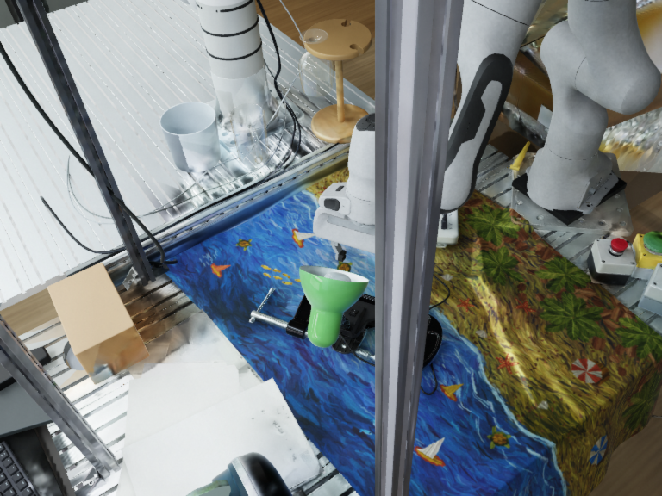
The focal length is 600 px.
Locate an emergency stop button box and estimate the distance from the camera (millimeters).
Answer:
[604,261], 1232 millimeters

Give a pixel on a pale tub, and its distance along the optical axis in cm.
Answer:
(199, 145), 140.7 cm

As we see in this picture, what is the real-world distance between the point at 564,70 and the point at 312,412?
82.0cm

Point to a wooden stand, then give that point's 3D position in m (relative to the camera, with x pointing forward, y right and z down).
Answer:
(355, 36), at (1.379, 0.056, -0.482)

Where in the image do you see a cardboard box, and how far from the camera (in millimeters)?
(96, 345), 1105 millimeters

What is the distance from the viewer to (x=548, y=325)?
1.215 m

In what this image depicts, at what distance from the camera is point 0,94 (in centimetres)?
174.1

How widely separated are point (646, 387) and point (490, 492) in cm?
41.0

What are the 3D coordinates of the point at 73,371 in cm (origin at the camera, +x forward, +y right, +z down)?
(119.4, -50.8, 24.4)

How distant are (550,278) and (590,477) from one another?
399 millimetres

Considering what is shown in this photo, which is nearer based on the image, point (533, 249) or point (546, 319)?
point (546, 319)

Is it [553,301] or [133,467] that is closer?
[133,467]

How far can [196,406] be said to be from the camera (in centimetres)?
112.9

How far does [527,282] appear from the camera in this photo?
1288 millimetres

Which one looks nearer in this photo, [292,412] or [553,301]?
[292,412]

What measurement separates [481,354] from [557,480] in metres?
0.256

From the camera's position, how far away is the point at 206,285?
132.3 centimetres

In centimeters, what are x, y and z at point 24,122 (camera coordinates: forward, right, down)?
(163.5, -82.8, -33.9)

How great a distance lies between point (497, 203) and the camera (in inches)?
57.12

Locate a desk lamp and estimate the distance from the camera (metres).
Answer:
[330, 300], 0.945 metres

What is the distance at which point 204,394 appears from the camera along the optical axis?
114.4 centimetres

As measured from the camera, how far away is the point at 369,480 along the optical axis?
1025mm
